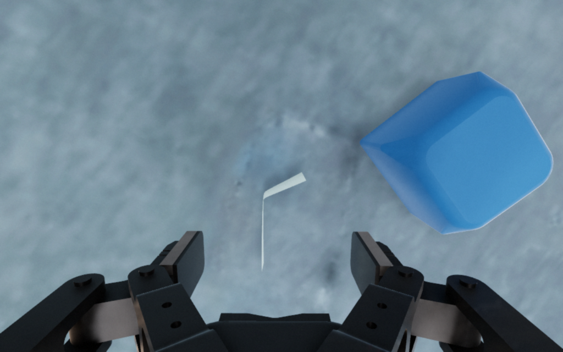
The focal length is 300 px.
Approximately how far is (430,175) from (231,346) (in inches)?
4.36

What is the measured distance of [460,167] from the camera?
13.7 centimetres

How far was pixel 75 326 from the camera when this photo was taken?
95 millimetres

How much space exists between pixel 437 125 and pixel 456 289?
0.073m

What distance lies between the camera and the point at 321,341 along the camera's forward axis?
0.245 ft

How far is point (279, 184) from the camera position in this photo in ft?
0.633

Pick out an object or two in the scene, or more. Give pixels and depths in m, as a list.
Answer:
- blue toy block (438, 174): 0.137 m
- bent pale strip (293, 182): 0.183 m

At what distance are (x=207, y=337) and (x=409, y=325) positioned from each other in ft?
0.180

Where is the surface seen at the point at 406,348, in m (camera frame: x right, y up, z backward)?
(0.035, -0.048, -0.084)

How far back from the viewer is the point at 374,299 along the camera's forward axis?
8.2cm

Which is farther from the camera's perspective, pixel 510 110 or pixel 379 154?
pixel 379 154

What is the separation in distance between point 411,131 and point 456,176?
0.029 m

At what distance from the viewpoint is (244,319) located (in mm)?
84

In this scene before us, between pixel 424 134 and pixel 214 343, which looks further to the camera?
pixel 424 134

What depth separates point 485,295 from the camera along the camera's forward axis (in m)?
0.093

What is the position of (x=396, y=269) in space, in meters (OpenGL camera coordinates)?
(0.041, -0.033, -0.107)

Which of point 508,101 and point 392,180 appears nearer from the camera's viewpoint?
point 508,101

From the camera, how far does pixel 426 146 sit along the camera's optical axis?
13.5 cm
